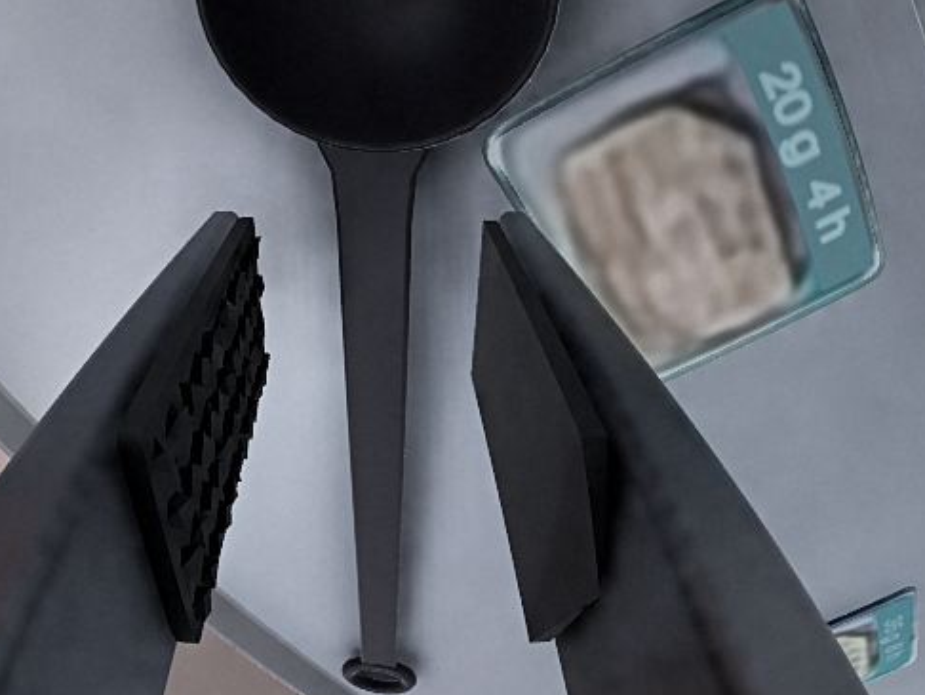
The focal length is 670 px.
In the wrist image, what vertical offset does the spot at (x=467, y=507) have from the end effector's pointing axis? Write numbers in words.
six centimetres down

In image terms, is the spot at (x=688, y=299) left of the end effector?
no

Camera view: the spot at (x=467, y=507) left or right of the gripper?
right

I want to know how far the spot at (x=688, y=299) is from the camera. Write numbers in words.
ten centimetres

